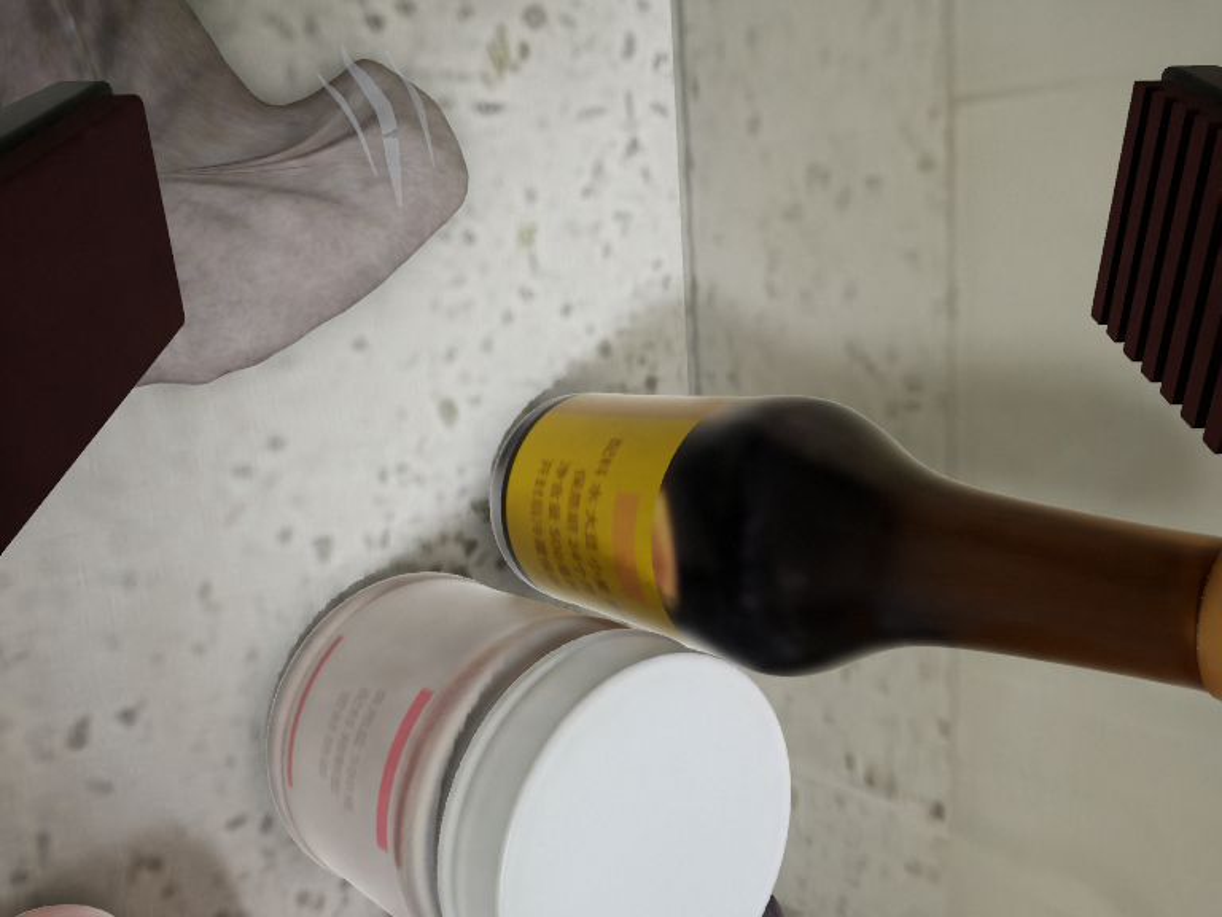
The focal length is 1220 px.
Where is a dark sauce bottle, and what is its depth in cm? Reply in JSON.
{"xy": [712, 561], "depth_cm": 29.8}
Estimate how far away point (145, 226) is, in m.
0.105
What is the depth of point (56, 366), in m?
0.088
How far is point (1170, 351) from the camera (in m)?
0.097
